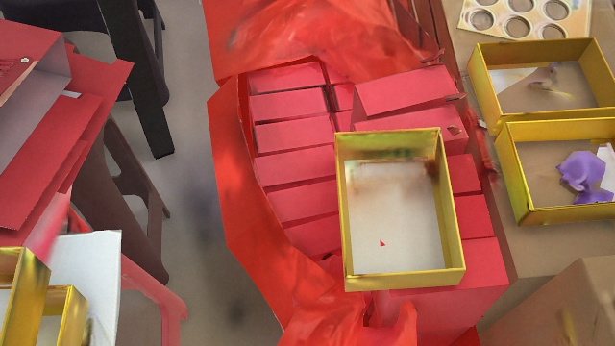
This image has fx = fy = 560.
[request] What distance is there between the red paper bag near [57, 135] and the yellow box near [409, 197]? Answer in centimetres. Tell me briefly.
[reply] My estimate is 38 centimeters.
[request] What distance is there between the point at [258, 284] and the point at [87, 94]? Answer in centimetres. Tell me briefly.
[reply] My estimate is 38 centimeters.
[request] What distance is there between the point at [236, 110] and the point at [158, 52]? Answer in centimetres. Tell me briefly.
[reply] My estimate is 32 centimeters.
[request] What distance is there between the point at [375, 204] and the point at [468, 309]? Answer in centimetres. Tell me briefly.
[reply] My estimate is 18 centimeters.
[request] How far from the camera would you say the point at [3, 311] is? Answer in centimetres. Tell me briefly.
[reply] Its depth is about 40 centimeters.
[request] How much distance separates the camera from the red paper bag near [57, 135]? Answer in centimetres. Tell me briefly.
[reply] Approximately 51 centimeters.
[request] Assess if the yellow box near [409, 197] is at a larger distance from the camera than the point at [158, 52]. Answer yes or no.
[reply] No.
